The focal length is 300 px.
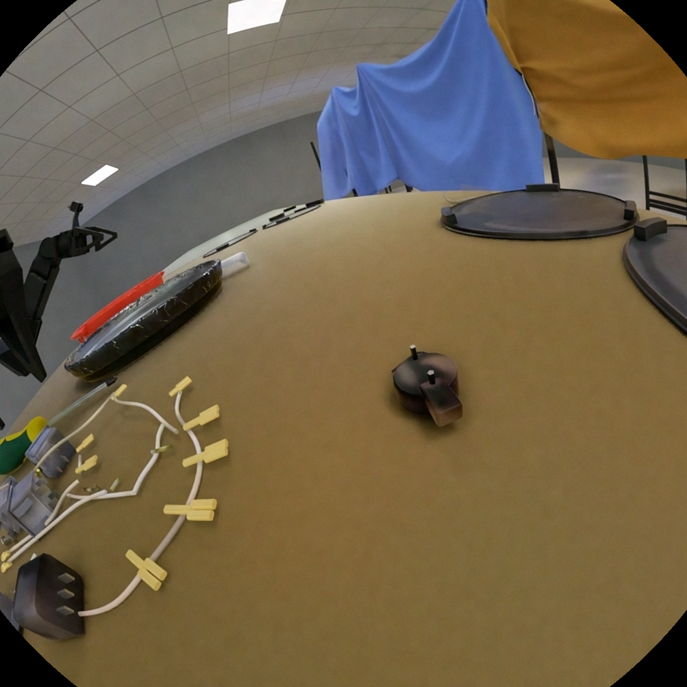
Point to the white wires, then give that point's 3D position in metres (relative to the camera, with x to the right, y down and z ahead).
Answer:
[187,509], at (-0.048, 0.051, 0.074)

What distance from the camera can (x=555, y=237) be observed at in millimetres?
158

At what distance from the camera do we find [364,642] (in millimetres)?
39

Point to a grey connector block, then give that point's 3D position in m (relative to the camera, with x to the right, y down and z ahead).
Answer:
(43, 502), at (-0.156, 0.083, 0.082)

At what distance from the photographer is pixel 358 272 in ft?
0.71

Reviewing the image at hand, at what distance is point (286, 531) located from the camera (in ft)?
0.22

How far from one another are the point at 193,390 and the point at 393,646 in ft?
0.49

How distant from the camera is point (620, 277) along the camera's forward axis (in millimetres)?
103

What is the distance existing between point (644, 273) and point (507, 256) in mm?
86

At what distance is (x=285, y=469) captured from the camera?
0.09 meters

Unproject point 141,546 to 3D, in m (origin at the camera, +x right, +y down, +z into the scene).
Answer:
(-0.070, 0.071, 0.071)

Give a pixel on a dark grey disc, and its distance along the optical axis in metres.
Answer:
(498,218), 0.224 metres

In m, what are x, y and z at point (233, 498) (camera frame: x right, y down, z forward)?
(-0.035, 0.049, 0.082)

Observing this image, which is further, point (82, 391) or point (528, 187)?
point (528, 187)

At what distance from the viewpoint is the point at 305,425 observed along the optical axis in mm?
102

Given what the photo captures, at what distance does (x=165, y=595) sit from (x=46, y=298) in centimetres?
87.2

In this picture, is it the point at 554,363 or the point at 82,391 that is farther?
the point at 82,391

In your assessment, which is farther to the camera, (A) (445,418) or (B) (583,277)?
(B) (583,277)

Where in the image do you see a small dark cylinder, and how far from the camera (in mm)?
(422, 385), 84 mm

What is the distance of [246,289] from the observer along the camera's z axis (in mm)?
292

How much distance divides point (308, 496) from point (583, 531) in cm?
7.1
